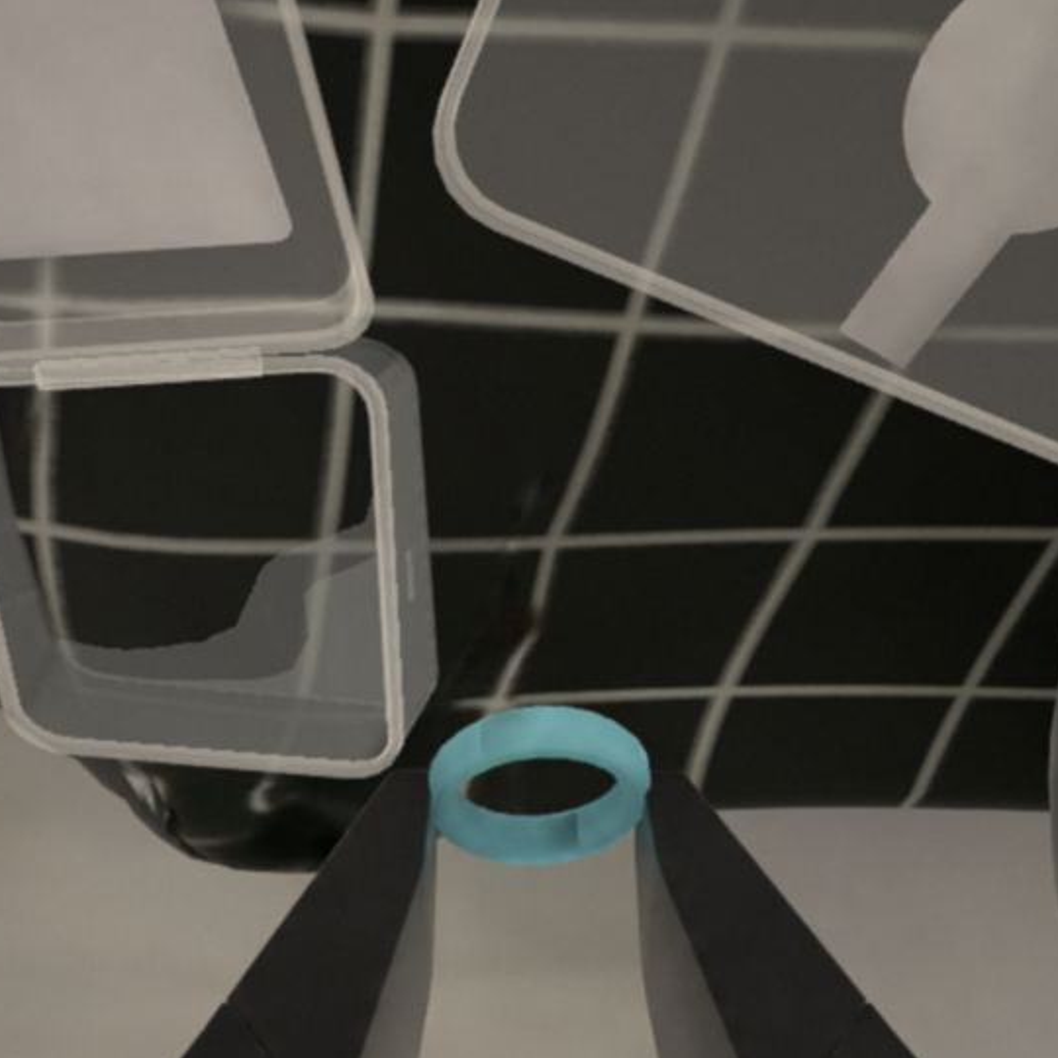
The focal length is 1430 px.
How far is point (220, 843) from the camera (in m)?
0.235
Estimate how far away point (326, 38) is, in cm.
15.0
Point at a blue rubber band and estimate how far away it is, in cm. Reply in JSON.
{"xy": [600, 737], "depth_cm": 12.4}
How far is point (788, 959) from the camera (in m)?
0.105
